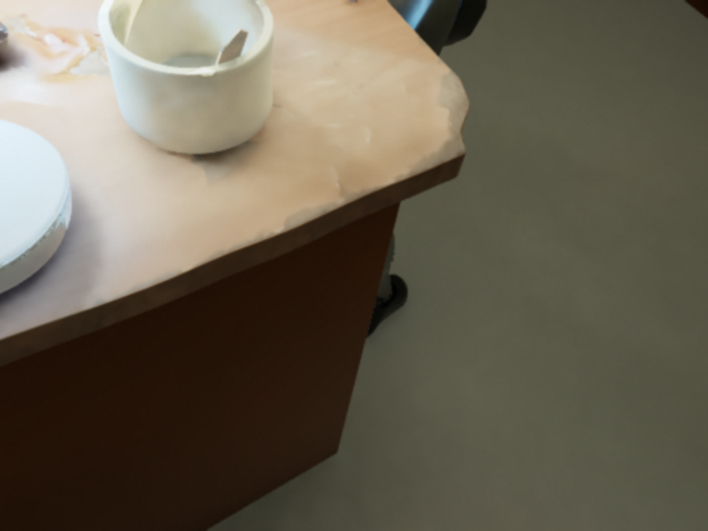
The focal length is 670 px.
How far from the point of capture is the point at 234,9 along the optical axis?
1.461ft

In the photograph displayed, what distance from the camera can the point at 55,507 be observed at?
0.64 metres

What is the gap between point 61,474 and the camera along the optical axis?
59.5cm

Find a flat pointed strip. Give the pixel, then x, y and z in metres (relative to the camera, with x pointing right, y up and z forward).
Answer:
(227, 55), at (-0.073, 0.122, 0.389)

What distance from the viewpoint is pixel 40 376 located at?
1.515 ft

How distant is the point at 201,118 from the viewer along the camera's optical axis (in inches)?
16.12

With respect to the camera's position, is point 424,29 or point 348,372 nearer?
point 424,29

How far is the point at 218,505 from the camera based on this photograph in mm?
938

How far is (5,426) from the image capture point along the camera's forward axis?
0.49 m

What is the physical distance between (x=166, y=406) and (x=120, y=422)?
42 mm

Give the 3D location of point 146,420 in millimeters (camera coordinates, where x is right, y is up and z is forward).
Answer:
(-186, -139, 605)

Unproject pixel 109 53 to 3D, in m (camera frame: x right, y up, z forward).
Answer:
(-0.142, 0.123, 0.394)

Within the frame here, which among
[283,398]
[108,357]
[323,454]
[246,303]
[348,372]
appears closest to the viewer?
[108,357]

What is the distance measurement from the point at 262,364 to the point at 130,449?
5.67 inches

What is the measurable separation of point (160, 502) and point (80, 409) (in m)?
0.32

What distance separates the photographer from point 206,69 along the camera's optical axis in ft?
1.26

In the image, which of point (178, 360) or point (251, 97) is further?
point (178, 360)

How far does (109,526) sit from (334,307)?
0.38m
